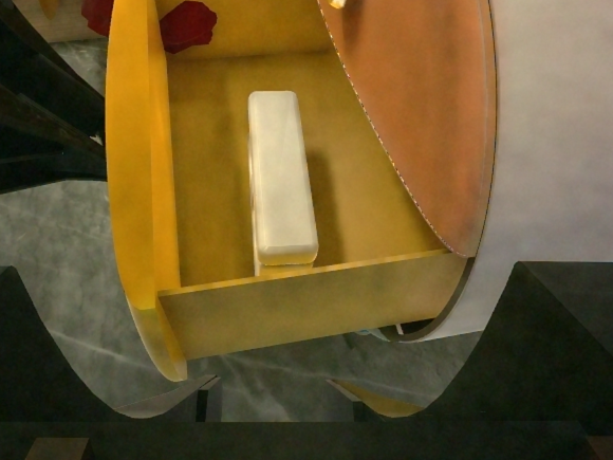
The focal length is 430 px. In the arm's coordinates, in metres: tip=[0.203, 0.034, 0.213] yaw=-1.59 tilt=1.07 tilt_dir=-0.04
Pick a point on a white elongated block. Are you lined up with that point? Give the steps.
White elongated block: at (271, 161)
Going straight down, the gripper lands at: (261, 436)
Offset right in the image ~ -0.001 m
Offset up in the image ~ 0.107 m
Image right, in the arm's axes = (cos(yaw), sin(yaw)) = (cos(-1.59), sin(-1.59)) = (-0.019, -1.000)
Image up, in the arm's axes = (-sin(yaw), cos(yaw)) = (1.000, -0.019)
Move = offset right * image right + offset up * image up = -0.001 * (-0.019, -1.000) + 0.107 * (1.000, -0.019) = (0.107, -0.001) m
Target = tip + move = (0.203, 0.034) + (0.107, -0.001) = (0.310, 0.033) m
Length of the move = sqrt(0.107**2 + (-0.001)**2) = 0.107 m
Lined up (within 0.02 m)? 0.107 >= 0.02, so no
